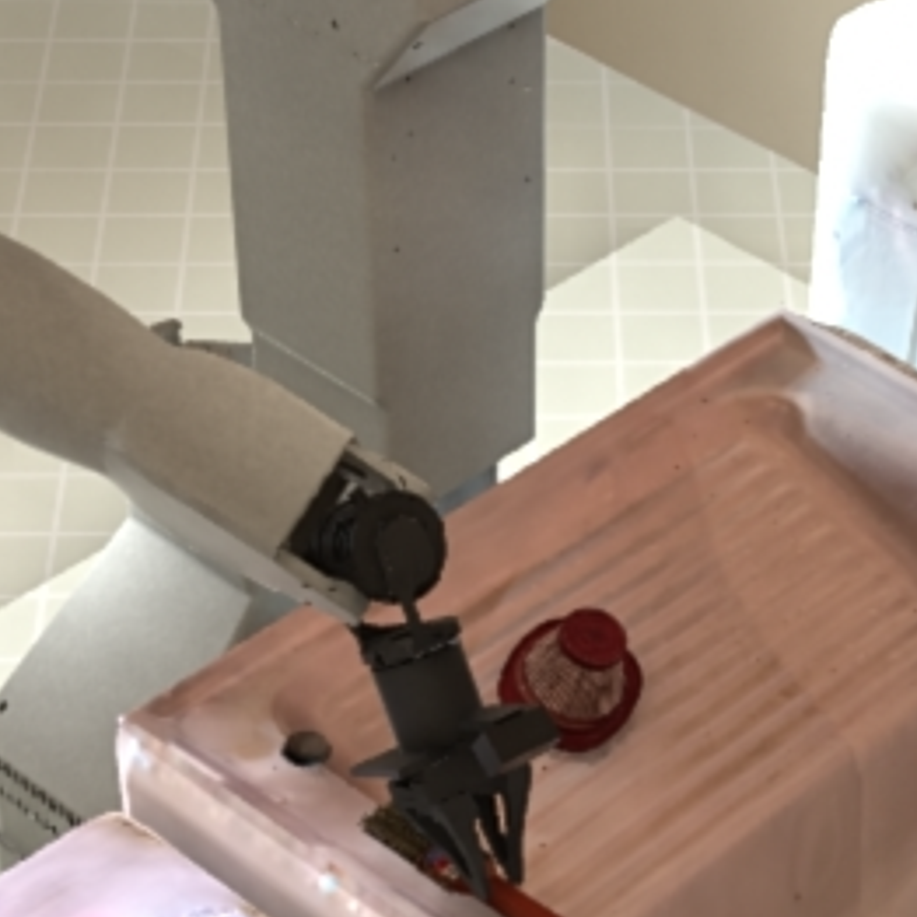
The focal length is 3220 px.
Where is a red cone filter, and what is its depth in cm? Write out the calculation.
Position in the image: (593, 691)
Edge pixels: (528, 633), (629, 720)
Size in the image = √((629 - 528)² + (720 - 633)²) = 133 px
Real size ≈ 9.2 cm
Depth = focal length × real size / size in the image = 3220 × 9.2 / 133 = 222.7 cm
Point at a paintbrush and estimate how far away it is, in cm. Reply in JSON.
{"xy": [523, 915], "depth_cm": 193.7}
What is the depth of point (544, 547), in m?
2.266
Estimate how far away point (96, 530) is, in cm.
357.0
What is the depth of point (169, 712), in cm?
209.5
